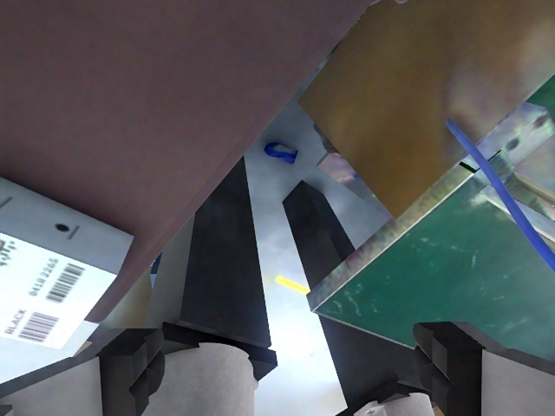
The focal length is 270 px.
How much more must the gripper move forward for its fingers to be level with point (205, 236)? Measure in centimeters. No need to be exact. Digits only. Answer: 38
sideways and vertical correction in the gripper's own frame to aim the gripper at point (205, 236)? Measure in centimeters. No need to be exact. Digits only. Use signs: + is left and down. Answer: +13, +3
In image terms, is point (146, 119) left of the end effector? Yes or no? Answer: Yes.
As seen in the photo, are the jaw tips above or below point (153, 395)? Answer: Above.
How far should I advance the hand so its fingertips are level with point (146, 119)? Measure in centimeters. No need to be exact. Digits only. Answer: 6
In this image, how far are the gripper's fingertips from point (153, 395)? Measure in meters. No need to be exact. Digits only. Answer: 0.29
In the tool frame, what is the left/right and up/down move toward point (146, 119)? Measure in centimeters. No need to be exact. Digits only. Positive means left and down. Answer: +7, -9
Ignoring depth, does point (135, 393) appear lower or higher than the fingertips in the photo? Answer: Lower.
